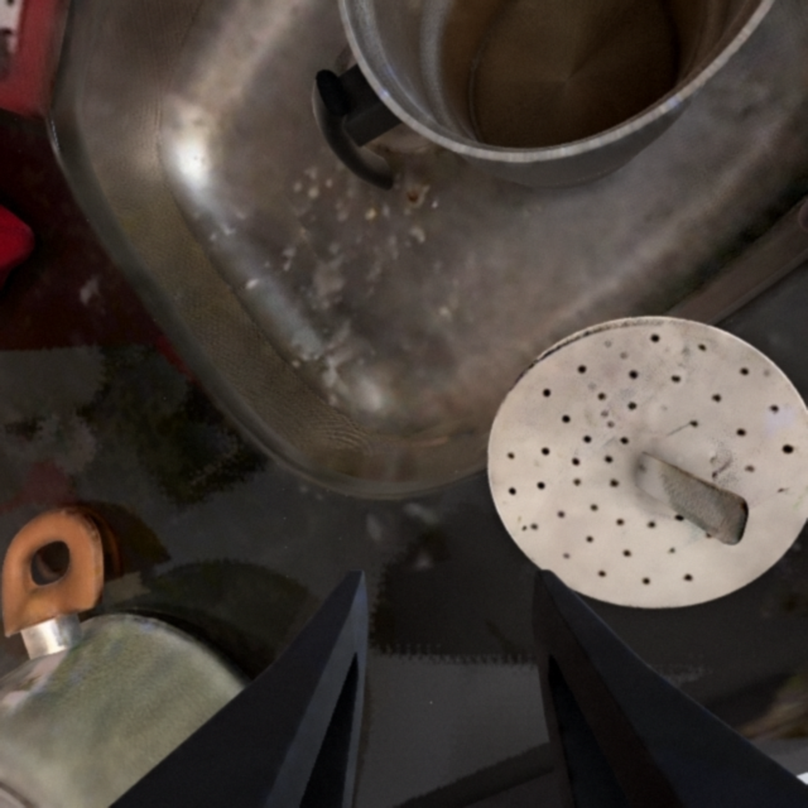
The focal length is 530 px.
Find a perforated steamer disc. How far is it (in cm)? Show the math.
Position in the image: (629, 412)
Endpoints: (647, 317), (647, 608)
Span in the image = 608 − 317 = 291 px
Actual span ≈ 11.8 cm
Depth = focal length × actual span ÷ span in the image = 530 × 11.8 ÷ 291 = 21.5 cm
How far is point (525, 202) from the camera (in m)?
0.305
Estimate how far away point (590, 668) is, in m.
0.070
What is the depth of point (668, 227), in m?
0.283
